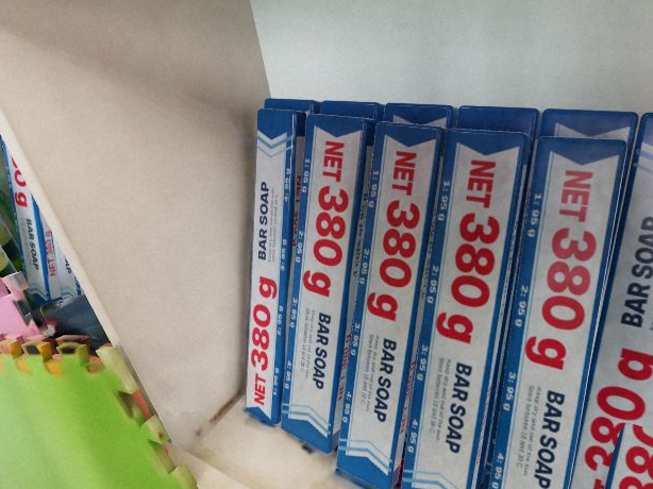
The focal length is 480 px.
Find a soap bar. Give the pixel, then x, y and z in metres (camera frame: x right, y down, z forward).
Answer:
[576,174], at (0.172, -0.048, 0.317)

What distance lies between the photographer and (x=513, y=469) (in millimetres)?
364

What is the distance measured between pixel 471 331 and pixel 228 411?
12.56 inches

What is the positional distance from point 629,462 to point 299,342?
0.30 metres

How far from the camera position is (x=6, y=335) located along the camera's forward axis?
57.6 cm

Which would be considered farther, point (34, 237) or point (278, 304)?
point (34, 237)

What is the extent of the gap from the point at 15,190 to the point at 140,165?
0.45m

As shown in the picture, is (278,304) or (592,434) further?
(278,304)

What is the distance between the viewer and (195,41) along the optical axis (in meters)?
0.43

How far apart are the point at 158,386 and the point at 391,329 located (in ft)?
0.77

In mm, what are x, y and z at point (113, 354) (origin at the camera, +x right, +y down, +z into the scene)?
(-182, 94, 418)

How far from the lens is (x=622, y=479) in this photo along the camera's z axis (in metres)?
0.34

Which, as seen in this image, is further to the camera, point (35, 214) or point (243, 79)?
point (35, 214)

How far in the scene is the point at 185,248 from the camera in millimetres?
464

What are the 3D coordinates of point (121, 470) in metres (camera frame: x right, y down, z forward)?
(-0.200, 0.222, 0.480)

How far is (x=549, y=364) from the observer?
0.34 m

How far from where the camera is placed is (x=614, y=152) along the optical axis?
30.4 centimetres

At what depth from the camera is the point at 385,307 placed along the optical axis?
41.3cm
